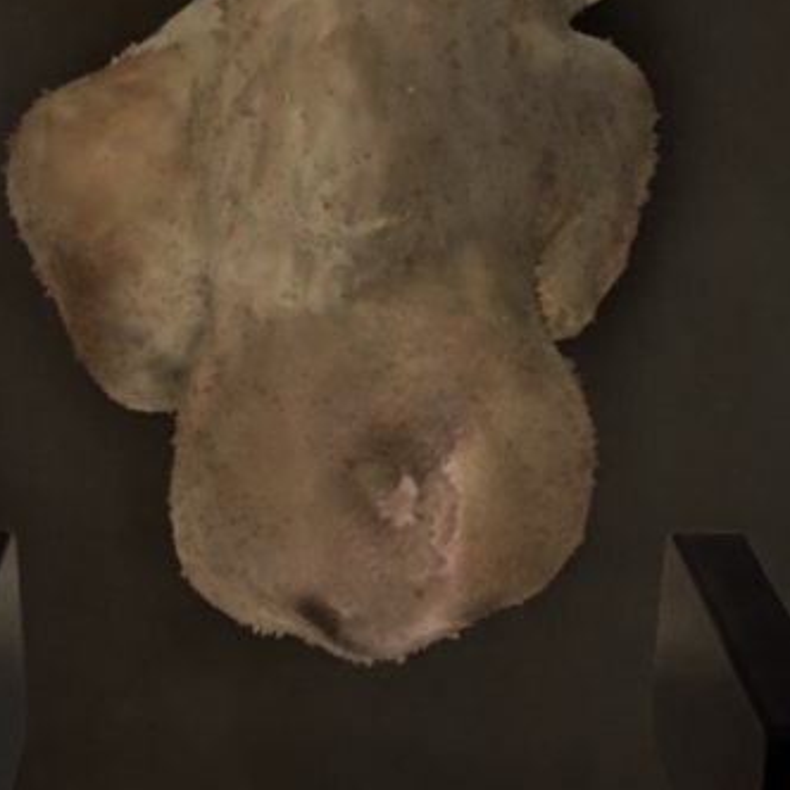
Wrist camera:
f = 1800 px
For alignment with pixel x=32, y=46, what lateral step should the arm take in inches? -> Best guess: 1.9 inches to the left.
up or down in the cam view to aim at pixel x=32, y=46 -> Looks like up.
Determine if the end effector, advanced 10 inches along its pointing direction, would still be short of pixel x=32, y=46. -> nope
